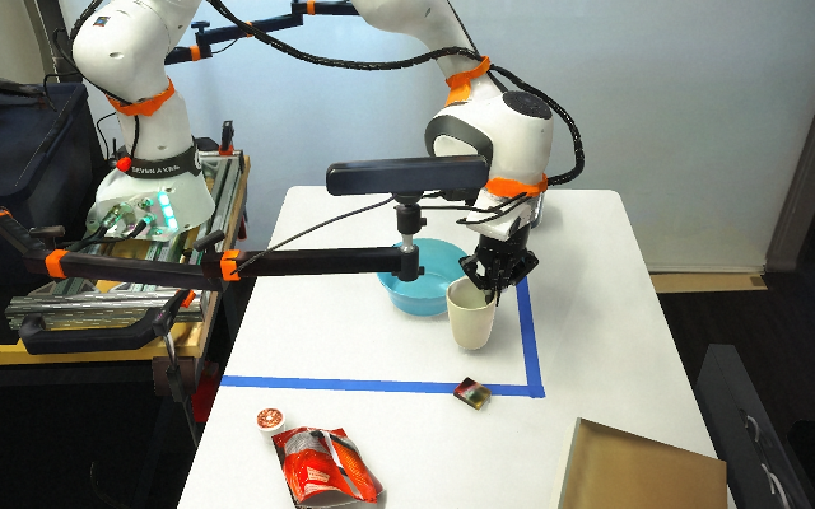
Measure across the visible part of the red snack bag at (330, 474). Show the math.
True size ≈ 11.1 cm
Edges: (315, 427), (341, 505)
Size in the image = sqrt((341 - 315)^2 + (505 - 427)^2) = 82 px
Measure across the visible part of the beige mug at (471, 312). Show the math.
True size ≈ 7.4 cm
Edges: (448, 309), (493, 316)
Size in the image = sqrt((493 - 448)^2 + (316 - 309)^2) = 46 px
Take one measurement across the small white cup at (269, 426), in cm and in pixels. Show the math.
True size ≈ 5.6 cm
Edges: (269, 406), (269, 445)
Size in the image = 445 - 406 = 39 px
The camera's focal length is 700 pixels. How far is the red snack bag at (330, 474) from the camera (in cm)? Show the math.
Depth = focal length * true size / size in the image = 700 * 11.1 / 82 = 94.8 cm
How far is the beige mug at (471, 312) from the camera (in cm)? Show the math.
Depth = focal length * true size / size in the image = 700 * 7.4 / 46 = 112.6 cm
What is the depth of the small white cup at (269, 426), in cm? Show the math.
Depth = focal length * true size / size in the image = 700 * 5.6 / 39 = 100.5 cm
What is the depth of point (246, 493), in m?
0.966
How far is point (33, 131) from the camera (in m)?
1.254
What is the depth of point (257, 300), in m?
1.295
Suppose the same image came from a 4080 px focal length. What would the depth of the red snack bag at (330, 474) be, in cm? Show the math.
Depth = focal length * true size / size in the image = 4080 * 11.1 / 82 = 552.3 cm
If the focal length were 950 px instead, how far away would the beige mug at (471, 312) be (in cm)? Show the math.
Depth = focal length * true size / size in the image = 950 * 7.4 / 46 = 152.8 cm
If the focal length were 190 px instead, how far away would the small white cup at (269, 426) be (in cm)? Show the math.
Depth = focal length * true size / size in the image = 190 * 5.6 / 39 = 27.3 cm
